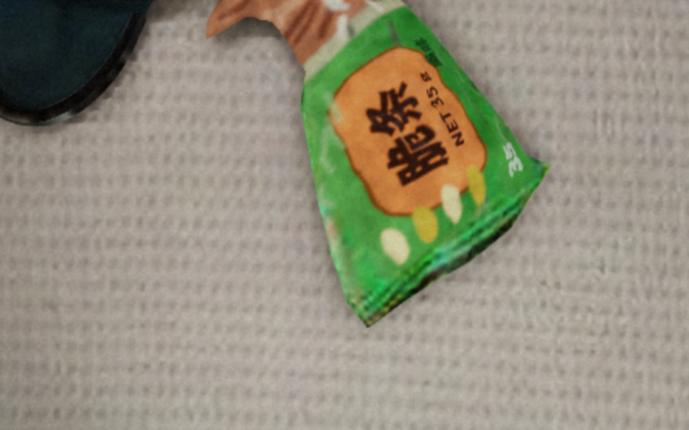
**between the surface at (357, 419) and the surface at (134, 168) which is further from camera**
My answer is the surface at (357, 419).

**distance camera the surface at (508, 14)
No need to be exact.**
19 cm or so.

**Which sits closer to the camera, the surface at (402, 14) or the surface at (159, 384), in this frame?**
That would be the surface at (402, 14).

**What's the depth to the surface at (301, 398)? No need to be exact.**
22 cm, roughly.

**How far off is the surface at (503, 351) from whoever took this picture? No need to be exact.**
About 22 cm from the camera.

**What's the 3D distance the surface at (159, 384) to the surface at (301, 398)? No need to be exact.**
Roughly 8 cm.

